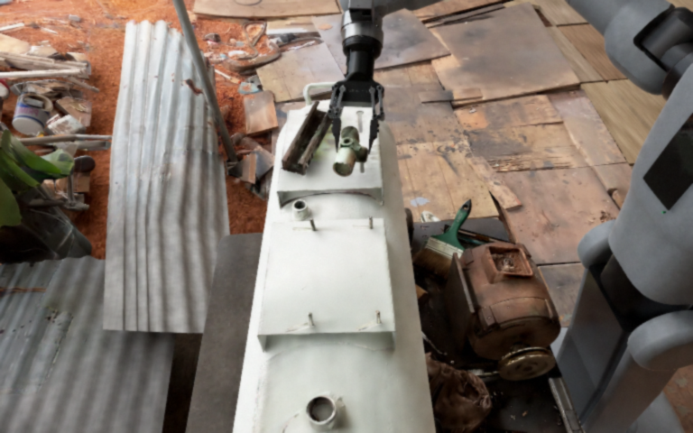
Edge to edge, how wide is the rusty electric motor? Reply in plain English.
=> Best guess: 22.2cm.
